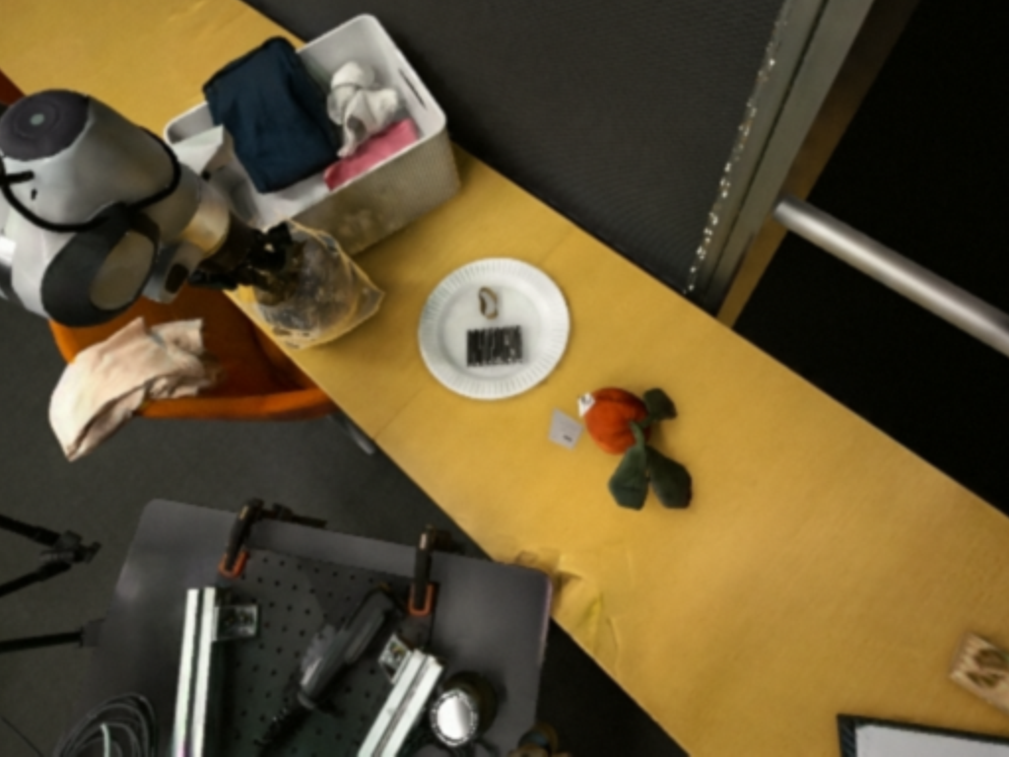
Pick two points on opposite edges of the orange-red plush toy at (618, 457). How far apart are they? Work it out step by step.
Real span ≈ 15.0 cm
Edges: (616, 388), (621, 506)
Apparent span = sqrt((621 - 616)^2 + (506 - 388)^2) = 118 px
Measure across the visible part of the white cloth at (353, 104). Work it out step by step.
Real span ≈ 10.4 cm
Edges: (331, 82), (378, 129)
Apparent span = sqrt((378 - 331)^2 + (129 - 82)^2) = 66 px
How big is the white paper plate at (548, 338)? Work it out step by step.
Real span ≈ 22.5 cm
Edges: (420, 328), (569, 328)
Apparent span = 569 - 420 = 149 px
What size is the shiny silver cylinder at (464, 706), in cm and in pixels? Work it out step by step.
Real span ≈ 8.9 cm
Edges: (435, 736), (489, 682)
Apparent span = sqrt((489 - 435)^2 + (736 - 682)^2) = 76 px
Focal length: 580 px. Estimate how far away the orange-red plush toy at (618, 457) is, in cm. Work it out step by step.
Depth = focal length * real span / apparent span = 580 * 15.0 / 118 = 73.7 cm
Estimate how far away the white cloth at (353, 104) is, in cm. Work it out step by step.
Depth = focal length * real span / apparent span = 580 * 10.4 / 66 = 91.4 cm
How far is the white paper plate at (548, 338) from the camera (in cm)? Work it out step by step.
Depth = focal length * real span / apparent span = 580 * 22.5 / 149 = 87.6 cm
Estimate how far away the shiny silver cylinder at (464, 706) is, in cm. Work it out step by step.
Depth = focal length * real span / apparent span = 580 * 8.9 / 76 = 67.9 cm
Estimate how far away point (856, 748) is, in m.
0.62
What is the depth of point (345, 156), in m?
0.99
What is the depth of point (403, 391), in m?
0.86
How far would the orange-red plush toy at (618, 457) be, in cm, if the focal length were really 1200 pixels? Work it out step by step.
Depth = focal length * real span / apparent span = 1200 * 15.0 / 118 = 152.5 cm
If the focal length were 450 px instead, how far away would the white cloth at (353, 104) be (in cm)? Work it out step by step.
Depth = focal length * real span / apparent span = 450 * 10.4 / 66 = 70.9 cm
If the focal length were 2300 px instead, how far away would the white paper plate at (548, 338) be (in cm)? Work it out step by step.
Depth = focal length * real span / apparent span = 2300 * 22.5 / 149 = 347.3 cm
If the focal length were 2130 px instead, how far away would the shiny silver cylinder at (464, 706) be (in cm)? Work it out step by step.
Depth = focal length * real span / apparent span = 2130 * 8.9 / 76 = 249.4 cm
